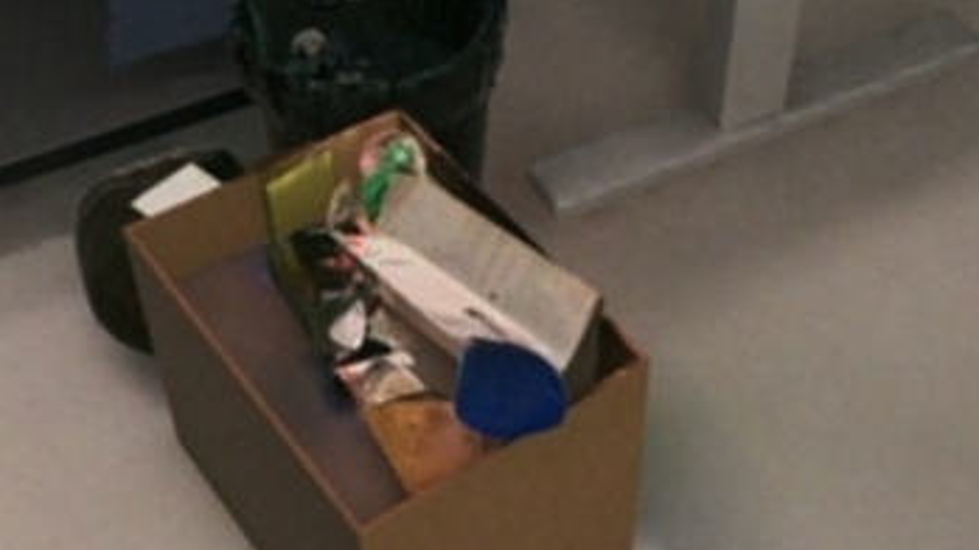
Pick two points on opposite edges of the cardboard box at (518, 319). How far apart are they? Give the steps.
Physical span ≈ 19.3 cm
Endpoints: (376, 226), (596, 370)
Apparent span = √((596 − 376)² + (370 − 226)²) = 263 px
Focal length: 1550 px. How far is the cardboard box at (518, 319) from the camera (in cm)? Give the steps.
Depth = focal length × physical span / apparent span = 1550 × 19.3 / 263 = 113.7 cm
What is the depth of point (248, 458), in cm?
114.9
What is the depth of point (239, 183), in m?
1.203
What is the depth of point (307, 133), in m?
1.297
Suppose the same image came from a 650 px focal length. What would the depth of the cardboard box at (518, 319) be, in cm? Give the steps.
Depth = focal length × physical span / apparent span = 650 × 19.3 / 263 = 47.7 cm
